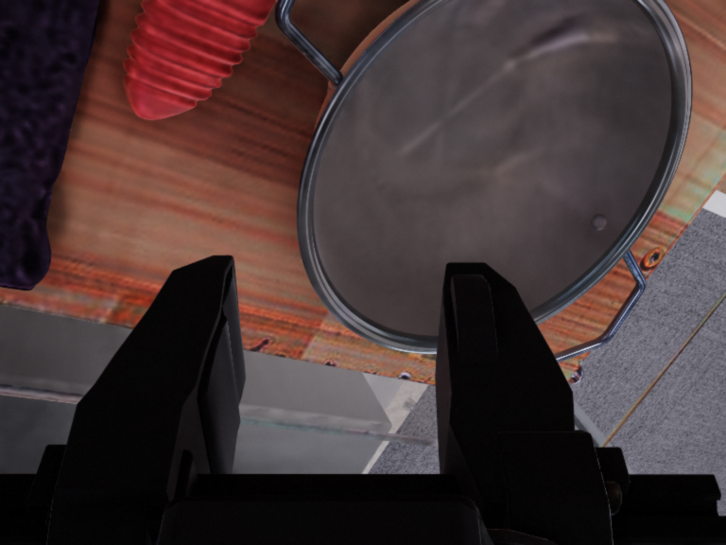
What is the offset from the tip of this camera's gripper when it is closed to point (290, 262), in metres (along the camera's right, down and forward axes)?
(-0.014, -0.010, 0.070)

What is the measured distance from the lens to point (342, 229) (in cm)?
20.5

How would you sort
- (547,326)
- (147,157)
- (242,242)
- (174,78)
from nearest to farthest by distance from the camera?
(174,78), (147,157), (242,242), (547,326)

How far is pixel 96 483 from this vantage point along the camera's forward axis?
10.1 centimetres

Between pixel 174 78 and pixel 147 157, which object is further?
pixel 147 157

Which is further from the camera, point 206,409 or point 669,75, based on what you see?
point 669,75

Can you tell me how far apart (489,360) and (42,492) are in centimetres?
6.2

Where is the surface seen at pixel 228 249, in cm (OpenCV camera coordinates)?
(-3.2, -0.6, 20.8)

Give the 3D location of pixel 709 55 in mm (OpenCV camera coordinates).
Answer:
(92, -58, 231)

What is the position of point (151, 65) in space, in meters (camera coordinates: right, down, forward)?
(-0.039, -0.038, 0.162)

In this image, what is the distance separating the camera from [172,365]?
0.117 meters

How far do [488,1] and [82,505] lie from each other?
13.7 cm

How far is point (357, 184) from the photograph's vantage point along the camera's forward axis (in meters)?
0.208

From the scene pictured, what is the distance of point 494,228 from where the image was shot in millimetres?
227

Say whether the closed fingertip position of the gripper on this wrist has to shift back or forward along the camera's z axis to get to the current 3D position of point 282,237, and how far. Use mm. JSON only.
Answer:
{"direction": "forward", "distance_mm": 64}

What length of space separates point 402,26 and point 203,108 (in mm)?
51

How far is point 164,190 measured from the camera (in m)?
0.192

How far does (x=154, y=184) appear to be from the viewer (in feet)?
0.624

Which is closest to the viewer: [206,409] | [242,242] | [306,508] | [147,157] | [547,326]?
[306,508]

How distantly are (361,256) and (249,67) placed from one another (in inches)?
2.10

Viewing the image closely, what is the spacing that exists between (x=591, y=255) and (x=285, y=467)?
0.420 meters

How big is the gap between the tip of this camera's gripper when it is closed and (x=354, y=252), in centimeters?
6.2

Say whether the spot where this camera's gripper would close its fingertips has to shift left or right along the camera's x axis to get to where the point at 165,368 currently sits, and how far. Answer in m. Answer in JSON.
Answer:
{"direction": "left", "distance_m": 0.022}

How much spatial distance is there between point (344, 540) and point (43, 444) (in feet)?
1.559

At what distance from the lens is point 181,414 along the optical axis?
0.358ft

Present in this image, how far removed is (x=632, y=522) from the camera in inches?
4.31

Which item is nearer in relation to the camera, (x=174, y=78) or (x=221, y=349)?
(x=221, y=349)
